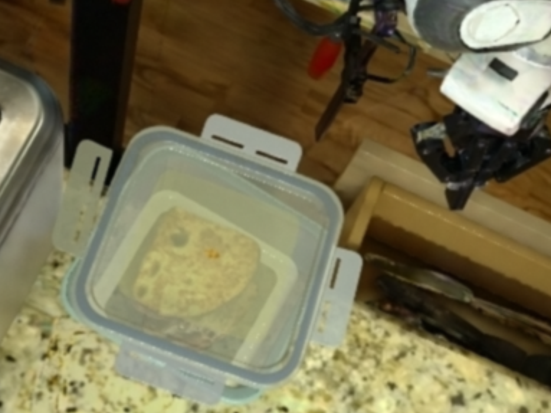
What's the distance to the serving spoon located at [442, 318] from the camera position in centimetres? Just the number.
102.5
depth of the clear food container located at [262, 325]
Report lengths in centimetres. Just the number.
75.8
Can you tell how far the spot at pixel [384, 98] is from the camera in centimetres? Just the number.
202.5
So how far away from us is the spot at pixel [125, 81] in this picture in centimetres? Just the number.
146.3
